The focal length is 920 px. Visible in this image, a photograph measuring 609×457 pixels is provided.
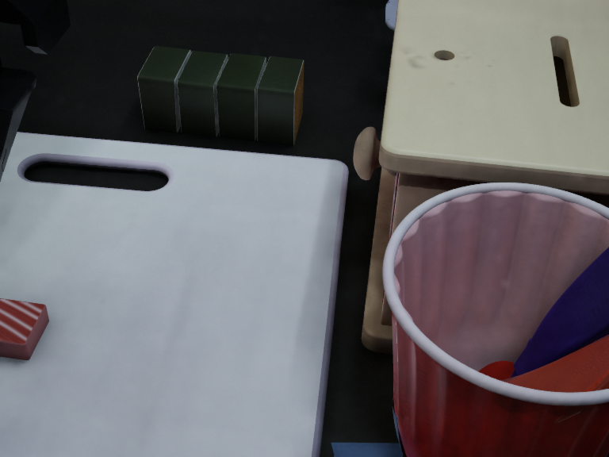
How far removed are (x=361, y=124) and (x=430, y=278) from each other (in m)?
0.232

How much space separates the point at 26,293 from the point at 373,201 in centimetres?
18.6

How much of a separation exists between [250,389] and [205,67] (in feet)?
0.707

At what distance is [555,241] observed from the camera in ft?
1.113

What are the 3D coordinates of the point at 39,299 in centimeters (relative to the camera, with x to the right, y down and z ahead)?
(-12.2, 3.3, 42.5)

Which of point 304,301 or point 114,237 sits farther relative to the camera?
point 114,237

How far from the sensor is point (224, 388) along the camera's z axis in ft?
1.275

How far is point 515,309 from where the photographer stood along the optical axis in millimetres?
359

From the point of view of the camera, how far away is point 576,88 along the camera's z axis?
387mm

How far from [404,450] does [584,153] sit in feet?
0.427

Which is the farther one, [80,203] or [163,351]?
[80,203]

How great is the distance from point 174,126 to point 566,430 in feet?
1.065

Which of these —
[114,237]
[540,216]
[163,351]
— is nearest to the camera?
[540,216]

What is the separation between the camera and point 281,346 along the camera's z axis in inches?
16.05

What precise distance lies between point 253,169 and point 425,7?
0.131 meters

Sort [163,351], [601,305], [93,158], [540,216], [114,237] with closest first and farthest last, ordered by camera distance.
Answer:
[601,305] < [540,216] < [163,351] < [114,237] < [93,158]

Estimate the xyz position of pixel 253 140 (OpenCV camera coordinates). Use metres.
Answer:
(-0.030, -0.051, 0.536)

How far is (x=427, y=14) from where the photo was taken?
431 mm

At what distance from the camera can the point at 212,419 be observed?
0.376 m

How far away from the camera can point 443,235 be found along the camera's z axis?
0.331 meters

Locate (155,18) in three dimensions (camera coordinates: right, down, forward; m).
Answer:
(-0.104, -0.147, 0.648)

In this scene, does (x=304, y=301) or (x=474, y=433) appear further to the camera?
(x=304, y=301)

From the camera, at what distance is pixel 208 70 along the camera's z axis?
52.6cm
